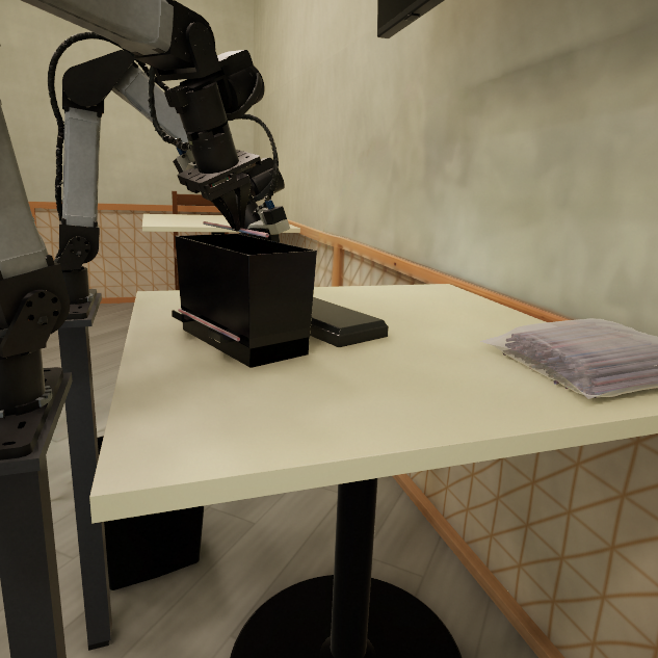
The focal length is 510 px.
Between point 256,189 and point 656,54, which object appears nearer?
point 656,54

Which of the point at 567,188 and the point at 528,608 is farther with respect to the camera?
the point at 528,608

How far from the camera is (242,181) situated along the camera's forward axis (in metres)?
0.701

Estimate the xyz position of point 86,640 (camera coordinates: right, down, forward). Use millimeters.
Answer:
(-527, 679, 1175)

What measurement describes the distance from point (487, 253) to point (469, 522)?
2.440 ft

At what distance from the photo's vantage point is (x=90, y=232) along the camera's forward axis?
0.912 meters

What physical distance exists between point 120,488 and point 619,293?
865 millimetres

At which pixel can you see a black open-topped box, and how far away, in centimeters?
(270, 303), 72.3 centimeters

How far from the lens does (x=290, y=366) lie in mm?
744

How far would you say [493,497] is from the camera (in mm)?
1319

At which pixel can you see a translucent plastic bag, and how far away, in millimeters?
(596, 344), 716 millimeters

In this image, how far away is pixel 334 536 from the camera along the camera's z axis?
4.968 feet

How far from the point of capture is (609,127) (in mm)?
902

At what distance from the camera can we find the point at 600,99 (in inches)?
36.10

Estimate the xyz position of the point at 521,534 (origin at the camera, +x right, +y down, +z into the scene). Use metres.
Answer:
(0.457, 0.487, 1.223)

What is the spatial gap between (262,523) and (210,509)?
0.177 meters

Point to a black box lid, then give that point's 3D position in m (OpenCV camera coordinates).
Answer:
[351,332], at (0.038, 0.004, 0.846)

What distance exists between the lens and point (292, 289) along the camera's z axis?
2.431 ft

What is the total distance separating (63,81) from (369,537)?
0.962m

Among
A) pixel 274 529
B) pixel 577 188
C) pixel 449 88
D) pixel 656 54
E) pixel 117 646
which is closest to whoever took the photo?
pixel 656 54
